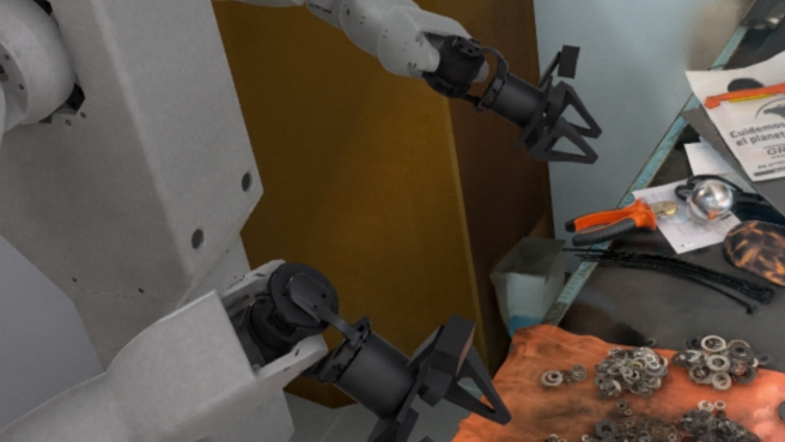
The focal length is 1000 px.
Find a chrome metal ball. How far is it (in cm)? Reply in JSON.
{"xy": [713, 194], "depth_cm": 134.4}
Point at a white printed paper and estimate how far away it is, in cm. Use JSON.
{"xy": [753, 143], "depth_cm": 145.6}
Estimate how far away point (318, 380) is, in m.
0.883
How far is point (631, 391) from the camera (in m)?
1.136
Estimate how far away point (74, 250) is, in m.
1.244
